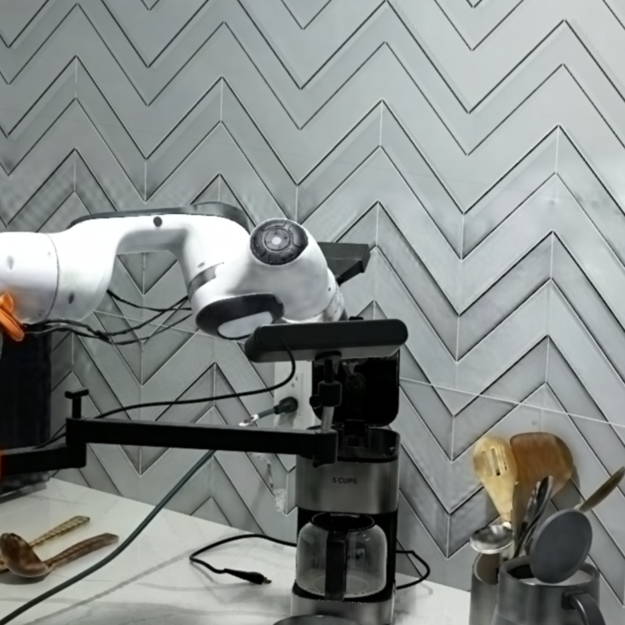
the dark wooden ladle near (31, 564) further than 2 m from cam
Write 1 for yes and 0 for no. 1
i need the depth for the glass coffee carafe near (346, 540)
Answer in metres. 3.48
The pale wooden spoon near (502, 503) is less than 7.4 m from camera, true? Write 1 for yes and 0 for no. 1
Point (490, 425) is how far from the camera in metres? 3.63
How far apart, point to point, are the pale wooden spoon near (502, 503) and the glass coffee carafe near (346, 540) in metres? 0.23
what depth is point (489, 521) at
Answer in metres. 3.66
What's the z-distance of point (432, 402) from the camera in metres? 3.69
